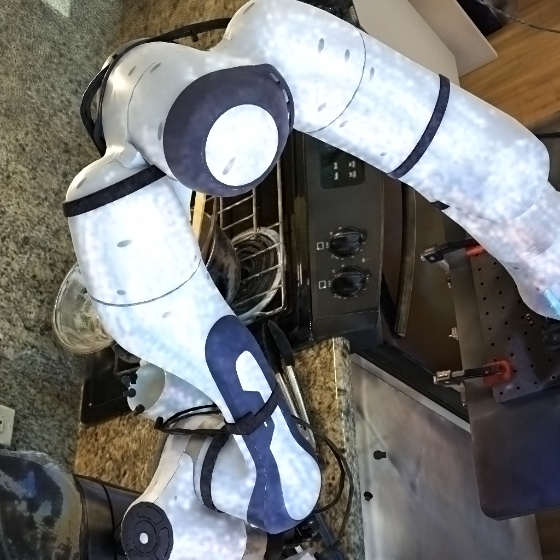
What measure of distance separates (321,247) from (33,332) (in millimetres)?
607

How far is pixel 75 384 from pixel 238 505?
0.93 m

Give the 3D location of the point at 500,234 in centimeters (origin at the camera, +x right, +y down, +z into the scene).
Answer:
(25.6, -5.2, 104.2)

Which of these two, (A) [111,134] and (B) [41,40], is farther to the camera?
(B) [41,40]

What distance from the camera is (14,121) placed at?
1881 mm

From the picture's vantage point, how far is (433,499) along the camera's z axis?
1.57 metres

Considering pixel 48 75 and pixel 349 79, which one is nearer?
pixel 349 79

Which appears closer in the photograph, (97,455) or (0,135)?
(97,455)

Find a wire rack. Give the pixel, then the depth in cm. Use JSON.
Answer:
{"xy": [284, 297], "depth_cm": 149.5}

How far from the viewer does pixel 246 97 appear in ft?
2.32

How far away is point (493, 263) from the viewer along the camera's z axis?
4.397ft

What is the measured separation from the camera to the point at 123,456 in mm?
1630

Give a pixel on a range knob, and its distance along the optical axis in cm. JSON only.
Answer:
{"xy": [341, 238], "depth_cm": 149.2}

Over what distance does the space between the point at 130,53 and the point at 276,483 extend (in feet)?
1.41

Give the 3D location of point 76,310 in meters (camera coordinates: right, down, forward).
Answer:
(-0.396, 0.059, 1.749)

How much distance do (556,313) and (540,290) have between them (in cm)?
5.8

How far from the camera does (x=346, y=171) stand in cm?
158.3

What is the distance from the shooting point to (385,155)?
88.7 centimetres

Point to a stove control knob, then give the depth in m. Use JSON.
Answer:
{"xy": [344, 277], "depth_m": 1.451}

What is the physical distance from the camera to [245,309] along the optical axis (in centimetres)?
160.7
